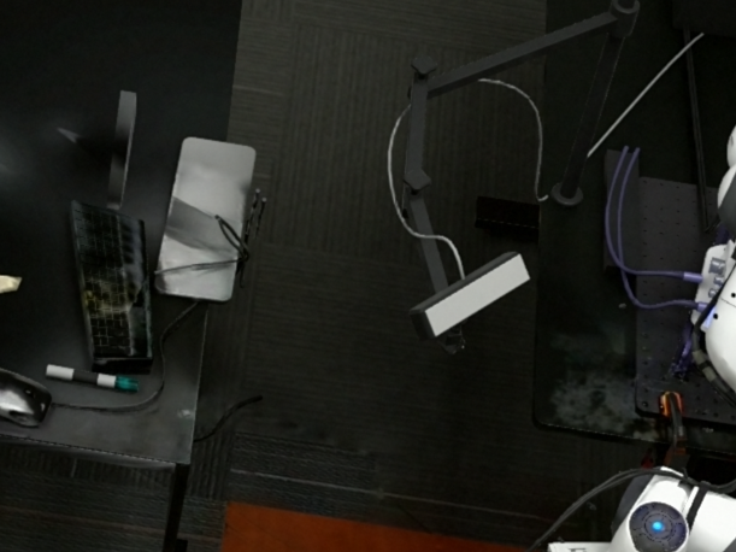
Tell me how far it is between the dark keyboard located at (105,297) and the point at (694,207). (in cm) Just the number. 93
How far from the point at (154,186) is the point at (86,189)? (in cm) Just the number. 10
In this picture, how far from the camera is the dark keyboard located at (105,297)? (in cm) Just the number. 339
Please tell me the depth of the point at (694,207) as seen from the camera. (in cm) Just the number. 372
I'd like to know how much farther the point at (501,250) is than the point at (619,194) from where the camera is. (in cm) Just the number. 94
Which is closer to where the photo was taken from, the point at (147,517) or the point at (86,189)? point at (86,189)
I want to know how far the point at (125,547) is from the camera. (in cm) Just the number. 407
depth of the point at (154,186)
(in cm) Just the number. 359
